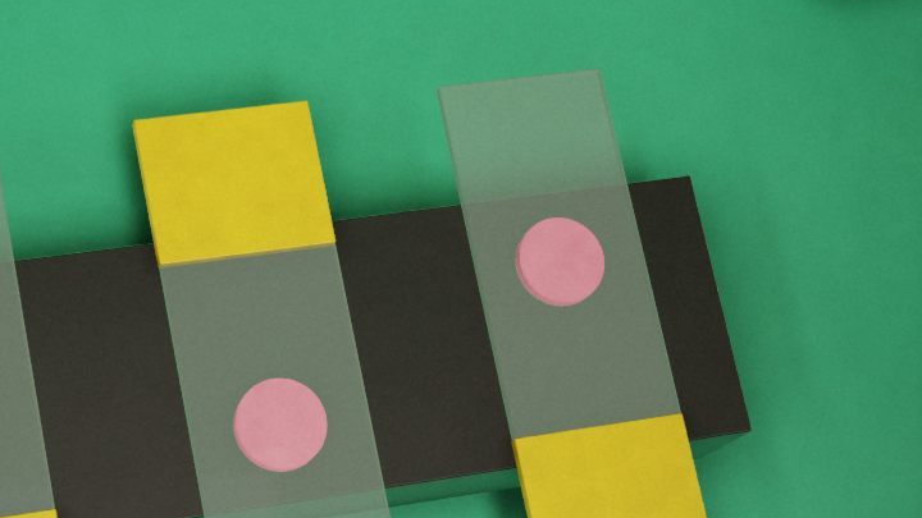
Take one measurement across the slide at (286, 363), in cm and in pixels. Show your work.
True size ≈ 2.6 cm
Opposite edges: (179, 383), (356, 351)
Apparent size = sqrt((356 - 179)^2 + (383 - 351)^2) = 180 px
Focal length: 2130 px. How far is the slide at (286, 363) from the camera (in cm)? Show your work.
Depth = focal length * true size / apparent size = 2130 * 2.6 / 180 = 30.8 cm
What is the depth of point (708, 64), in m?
0.350
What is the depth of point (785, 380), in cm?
33.8
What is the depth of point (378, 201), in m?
0.333
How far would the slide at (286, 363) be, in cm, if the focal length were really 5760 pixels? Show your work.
Depth = focal length * true size / apparent size = 5760 * 2.6 / 180 = 83.2 cm
